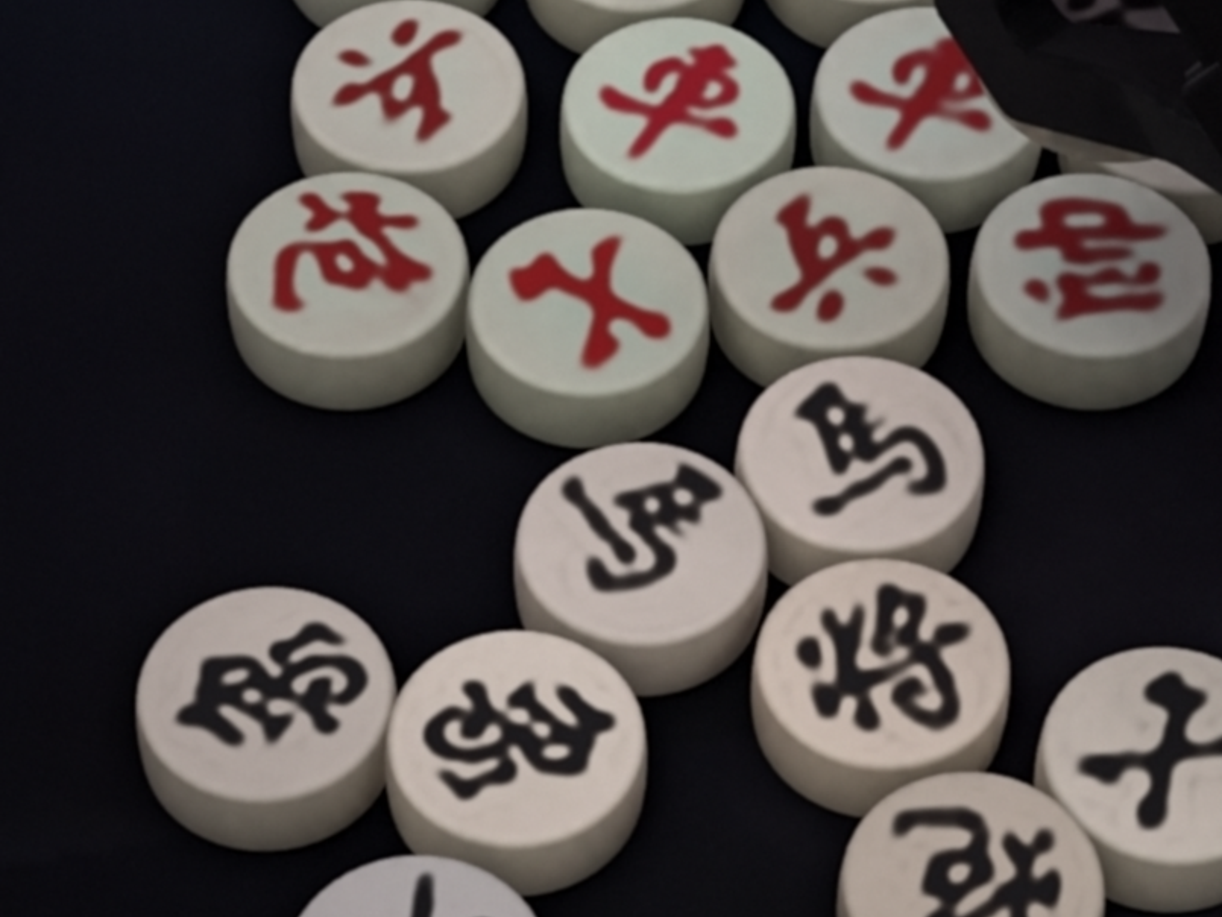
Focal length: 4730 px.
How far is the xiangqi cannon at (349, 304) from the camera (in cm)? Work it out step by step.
Real size ≈ 2.8 cm
Edges: (349, 173), (349, 409)
Apparent size = 409 − 173 = 236 px
Distance from the camera = focal length × real size / apparent size = 4730 × 2.8 / 236 = 56.1 cm
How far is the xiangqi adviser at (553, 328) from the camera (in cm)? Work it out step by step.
Real size ≈ 2.6 cm
Edges: (466, 328), (708, 328)
Apparent size = 708 − 466 = 242 px
Distance from the camera = focal length × real size / apparent size = 4730 × 2.6 / 242 = 50.8 cm
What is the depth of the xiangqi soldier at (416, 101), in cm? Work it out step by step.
Real size ≈ 2.7 cm
Edges: (296, 68), (524, 132)
Apparent size = √((524 − 296)² + (132 − 68)²) = 237 px
Distance from the camera = focal length × real size / apparent size = 4730 × 2.7 / 237 = 53.9 cm
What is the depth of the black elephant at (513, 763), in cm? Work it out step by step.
Real size ≈ 2.6 cm
Edges: (385, 763), (646, 763)
Apparent size = 646 − 385 = 261 px
Distance from the camera = focal length × real size / apparent size = 4730 × 2.6 / 261 = 47.1 cm
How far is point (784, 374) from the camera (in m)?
0.519
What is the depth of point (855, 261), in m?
0.522
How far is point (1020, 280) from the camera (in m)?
0.521
